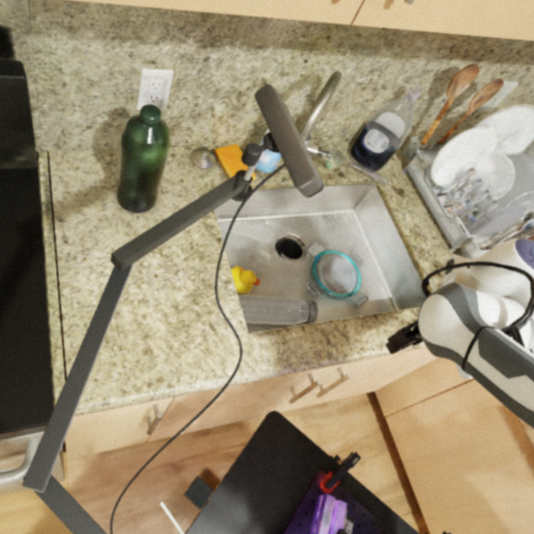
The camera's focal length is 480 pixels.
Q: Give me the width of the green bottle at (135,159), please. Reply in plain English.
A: The real-world width of the green bottle at (135,159) is close to 0.3 feet.
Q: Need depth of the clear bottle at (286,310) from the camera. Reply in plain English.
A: The camera sees the clear bottle at (286,310) at a depth of 3.9 feet.
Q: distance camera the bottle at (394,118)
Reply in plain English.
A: The camera sees the bottle at (394,118) at a depth of 4.1 feet.
